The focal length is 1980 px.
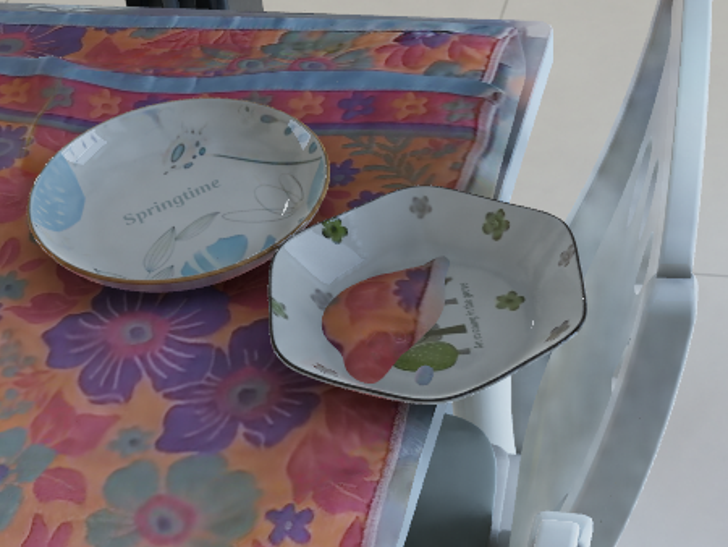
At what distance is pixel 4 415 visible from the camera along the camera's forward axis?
119.6 centimetres

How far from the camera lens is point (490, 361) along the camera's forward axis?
3.888ft

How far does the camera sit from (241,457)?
1.145 meters

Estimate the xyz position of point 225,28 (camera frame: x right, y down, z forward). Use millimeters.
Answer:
(-107, -189, 1525)

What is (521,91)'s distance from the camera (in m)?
1.423

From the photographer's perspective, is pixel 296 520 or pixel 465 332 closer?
pixel 296 520

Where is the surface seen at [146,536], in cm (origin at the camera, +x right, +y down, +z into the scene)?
(-12.2, 14.7, 110.6)

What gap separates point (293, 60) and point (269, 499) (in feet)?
1.501

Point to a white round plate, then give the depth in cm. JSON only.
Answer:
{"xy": [123, 196], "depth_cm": 135.4}

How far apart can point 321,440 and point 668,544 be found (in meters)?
1.006

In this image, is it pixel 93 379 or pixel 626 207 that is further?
pixel 626 207

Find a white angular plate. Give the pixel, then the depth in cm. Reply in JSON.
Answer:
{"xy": [490, 275], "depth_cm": 124.7}

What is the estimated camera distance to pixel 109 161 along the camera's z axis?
1.377m

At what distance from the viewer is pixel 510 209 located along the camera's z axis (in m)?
1.254

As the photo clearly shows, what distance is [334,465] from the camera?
3.700ft

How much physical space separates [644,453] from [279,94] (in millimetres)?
487

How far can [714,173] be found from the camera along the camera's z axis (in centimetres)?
255.3

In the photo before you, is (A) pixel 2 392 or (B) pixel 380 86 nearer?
(A) pixel 2 392

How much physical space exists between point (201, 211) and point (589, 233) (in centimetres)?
28.3
